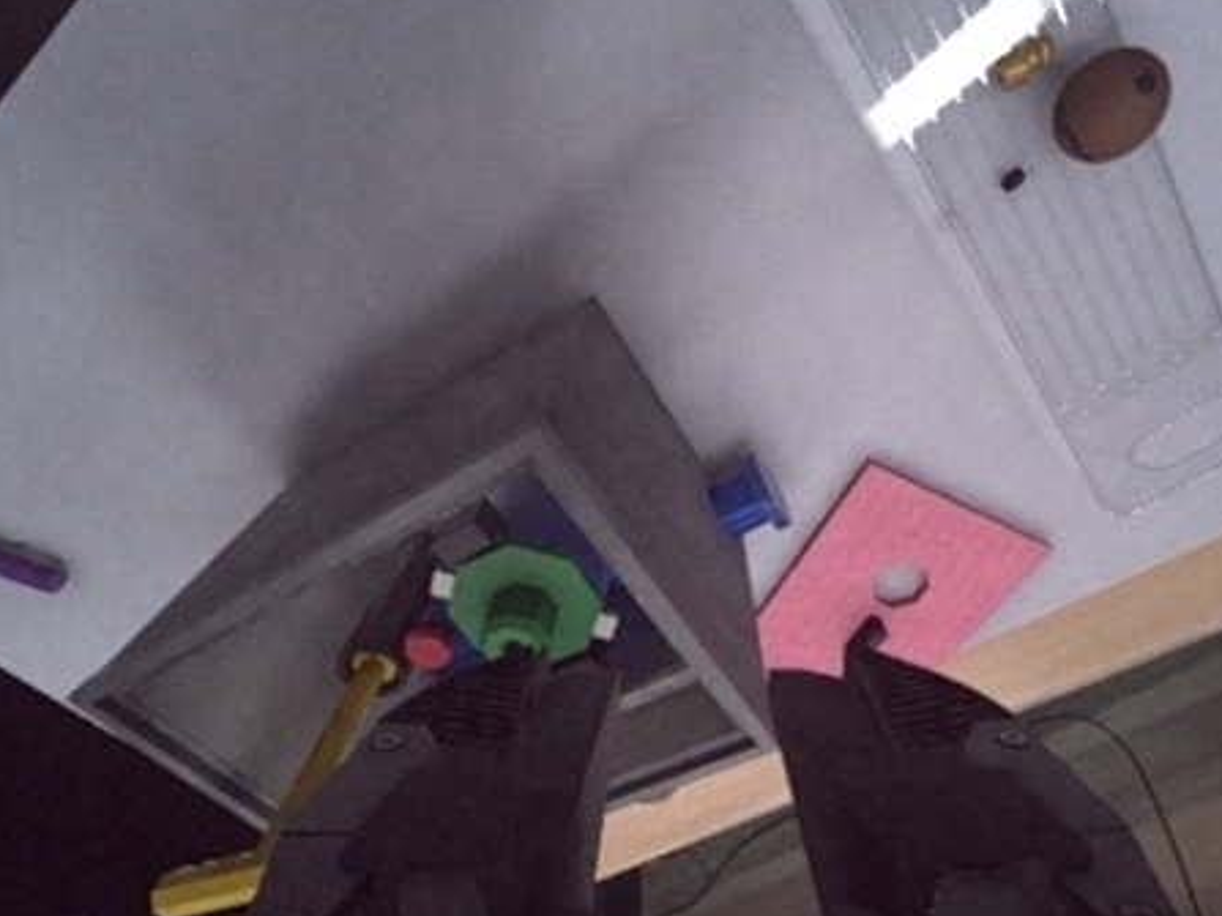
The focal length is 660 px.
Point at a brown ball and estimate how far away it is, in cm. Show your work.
Location: (1103, 124)
Opposite edges: (1077, 69), (1147, 140)
Size in pixels = √((1147 - 1077)² + (140 - 69)²) = 100 px
True size ≈ 3.5 cm
Distance = focal length × true size / size in pixels = 660 × 3.5 / 100 = 23.1 cm
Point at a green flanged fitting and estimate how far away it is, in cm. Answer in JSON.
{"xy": [504, 605], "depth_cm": 24.7}
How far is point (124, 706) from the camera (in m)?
0.239
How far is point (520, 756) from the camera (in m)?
0.104
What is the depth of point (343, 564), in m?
0.206
